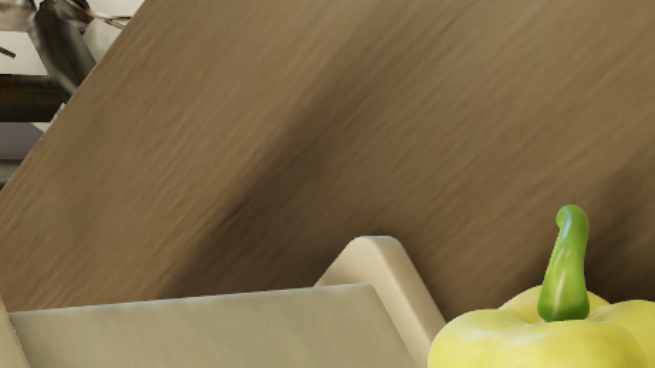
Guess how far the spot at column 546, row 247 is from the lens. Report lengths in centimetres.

Depth: 29.7 cm.

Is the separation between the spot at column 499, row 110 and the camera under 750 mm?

yes

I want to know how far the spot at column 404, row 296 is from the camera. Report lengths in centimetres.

Depth: 31.7 cm.

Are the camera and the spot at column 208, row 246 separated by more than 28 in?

no

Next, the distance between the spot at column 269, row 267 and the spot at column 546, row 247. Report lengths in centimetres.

About 9.3 cm.

